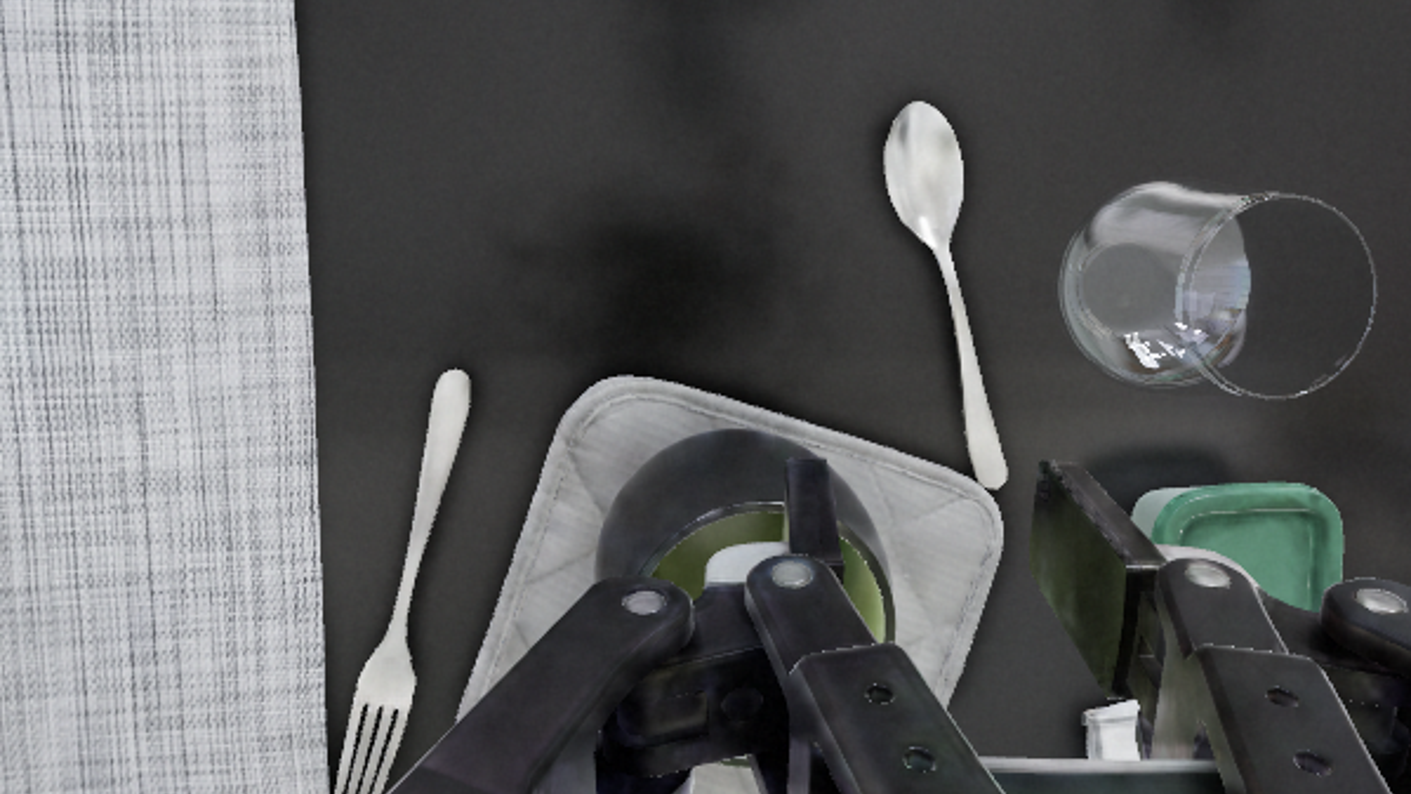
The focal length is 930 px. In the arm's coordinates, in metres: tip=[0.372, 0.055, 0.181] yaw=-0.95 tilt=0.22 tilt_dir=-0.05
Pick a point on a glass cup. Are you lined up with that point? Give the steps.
Glass cup: at (1202, 319)
Going straight down, the gripper lands at: (746, 346)
Offset right in the image ≈ 0.200 m
Offset up in the image ≈ 0.012 m
Image right, in the arm's axes = (cos(yaw), sin(yaw)) = (cos(-0.95), sin(-0.95)) = (0.582, -0.813)
Image up, in the arm's axes = (-sin(yaw), cos(yaw)) = (0.813, 0.582)
Move = offset right × image right + offset up × image up = 0.200 × (0.582, -0.813) + 0.012 × (0.813, 0.582) = (0.126, -0.156) m
New position = tip + move = (0.372, 0.055) + (0.126, -0.156) = (0.498, -0.101) m
Length of the move = √(0.126² + (-0.156)²) = 0.201 m
Lined up (within 0.02 m)? 0.201 ≥ 0.02, so no
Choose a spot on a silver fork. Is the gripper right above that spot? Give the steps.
Silver fork: at (385, 670)
Going straight down, the gripper lands at: (746, 346)
Offset right in the image ≈ -0.153 m
Offset up in the image ≈ -0.135 m
Image right, in the arm's axes = (cos(yaw), sin(yaw)) = (cos(-0.95), sin(-0.95)) = (0.582, -0.813)
Image up, in the arm's axes = (-sin(yaw), cos(yaw)) = (0.813, 0.582)
Move = offset right × image right + offset up × image up = -0.153 × (0.582, -0.813) + (-0.135) × (0.813, 0.582) = (-0.199, 0.046) m
New position = tip + move = (0.372, 0.055) + (-0.199, 0.046) = (0.173, 0.101) m
Length of the move = √((-0.199)² + 0.046²) = 0.204 m
Lined up (within 0.02 m)? 0.204 ≥ 0.02, so no
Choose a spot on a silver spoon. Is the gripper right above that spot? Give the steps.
Silver spoon: at (926, 166)
Going straight down, the gripper lands at: (746, 346)
Offset right in the image ≈ 0.078 m
Offset up in the image ≈ 0.078 m
Image right, in the arm's axes = (cos(yaw), sin(yaw)) = (cos(-0.95), sin(-0.95)) = (0.582, -0.813)
Image up, in the arm's axes = (-sin(yaw), cos(yaw)) = (0.813, 0.582)
Move = offset right × image right + offset up × image up = 0.078 × (0.582, -0.813) + 0.078 × (0.813, 0.582) = (0.109, -0.018) m
New position = tip + move = (0.372, 0.055) + (0.109, -0.018) = (0.481, 0.037) m
Length of the move = √(0.109² + (-0.018)²) = 0.110 m
Lined up (within 0.02 m)? 0.110 ≥ 0.02, so no
